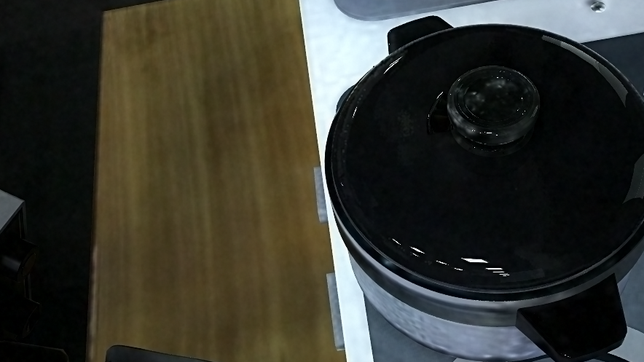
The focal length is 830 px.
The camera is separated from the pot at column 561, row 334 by 26.5 centimetres.
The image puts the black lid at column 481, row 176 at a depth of 27.8 centimetres.
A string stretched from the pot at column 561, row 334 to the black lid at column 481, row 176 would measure 5.7 centimetres.
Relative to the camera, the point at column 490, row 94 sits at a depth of 28.0 centimetres.
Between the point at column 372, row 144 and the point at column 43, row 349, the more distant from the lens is the point at column 43, row 349.
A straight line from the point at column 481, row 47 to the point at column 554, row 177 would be 6.4 centimetres long.
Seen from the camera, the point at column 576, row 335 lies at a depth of 26.5 centimetres.
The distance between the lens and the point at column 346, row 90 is 40.8 centimetres.
